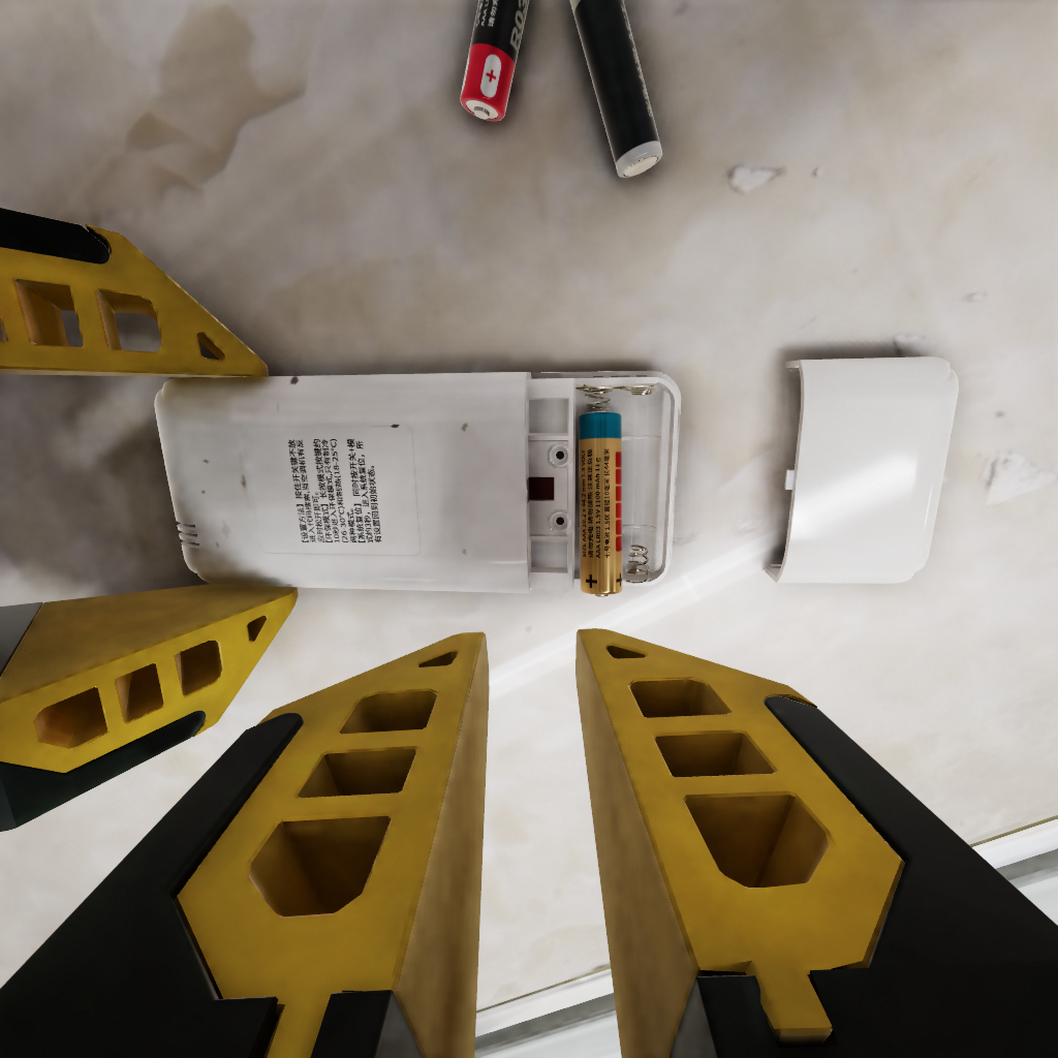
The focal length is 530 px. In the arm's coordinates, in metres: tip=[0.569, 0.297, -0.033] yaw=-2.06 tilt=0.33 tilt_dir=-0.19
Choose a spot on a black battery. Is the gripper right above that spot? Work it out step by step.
Black battery: pixel (507, 25)
Spot straight below the gripper: (544, 584)
Gap right in the picture: about -0.003 m
Gap up in the picture: about 0.119 m
Picture right, in the arm's axes = (cos(yaw), sin(yaw)) = (cos(-2.06), sin(-2.06)) = (-0.470, -0.883)
Picture up, in the arm's axes = (-sin(yaw), cos(yaw)) = (0.883, -0.470)
Move = gap right * picture right + gap up * picture up = -0.003 * (-0.470, -0.883) + 0.119 * (0.883, -0.470) = (0.106, -0.053) m
Goal = tip + move = (0.569, 0.297) + (0.106, -0.053) = (0.675, 0.244) m
Distance to move = sqrt(0.106^2 + (-0.053)^2) = 0.119 m
Lined up (within 0.02 m)? 0.119 >= 0.02, so no
